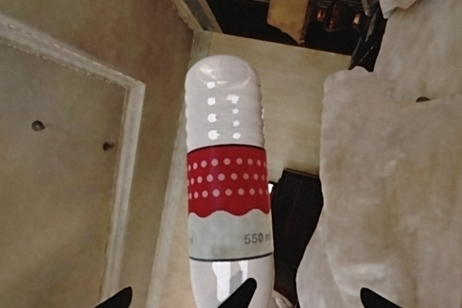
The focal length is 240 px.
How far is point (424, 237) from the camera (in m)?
0.307
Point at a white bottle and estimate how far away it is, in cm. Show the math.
Location: (229, 195)
Opposite edges: (187, 202), (270, 199)
Size in pixels = sqrt((270 - 187)**2 + (202 - 199)**2) = 83 px
Actual size ~ 5.9 cm
Distance = focal length * actual size / size in pixels = 240 * 5.9 / 83 = 17.1 cm
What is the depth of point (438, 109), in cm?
42.2
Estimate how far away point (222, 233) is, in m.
0.155
